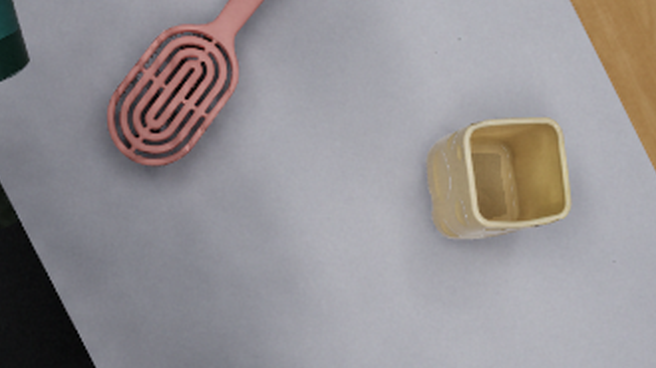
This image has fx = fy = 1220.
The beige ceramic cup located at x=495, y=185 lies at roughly 102.8 cm from the camera.
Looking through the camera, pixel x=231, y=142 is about 99.3 cm away.
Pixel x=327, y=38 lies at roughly 101.9 cm from the camera.
